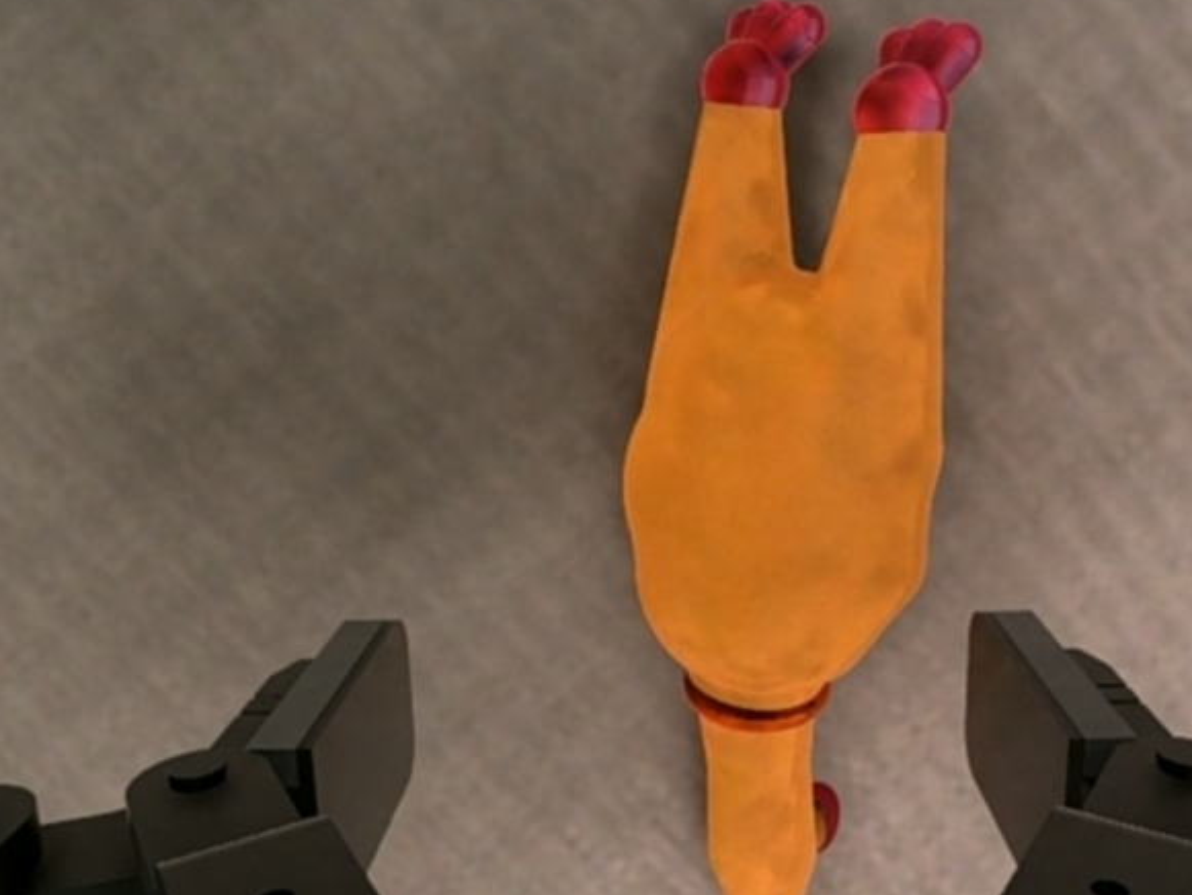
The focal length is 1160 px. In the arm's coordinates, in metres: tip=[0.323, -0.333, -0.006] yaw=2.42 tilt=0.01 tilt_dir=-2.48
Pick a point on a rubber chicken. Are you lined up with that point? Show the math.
Rubber chicken: at (846, 448)
Where the gripper would land: (687, 632)
Error right in the image ≈ 0.022 m
Error up in the image ≈ 0.028 m
Image right, in the arm's axes = (cos(yaw), sin(yaw)) = (cos(2.42), sin(2.42)) = (-0.751, 0.661)
Image up, in the arm's axes = (-sin(yaw), cos(yaw)) = (-0.661, -0.751)
Move = error right * image right + error up * image up = 0.022 * (-0.751, 0.661) + 0.028 * (-0.661, -0.751) = (-0.035, -0.006) m
Goal = tip + move = (0.323, -0.333) + (-0.035, -0.006) = (0.288, -0.339) m
Length of the move = sqrt((-0.035)^2 + (-0.006)^2) = 0.036 m
Lined up (within 0.02 m)? 0.036 >= 0.02, so no
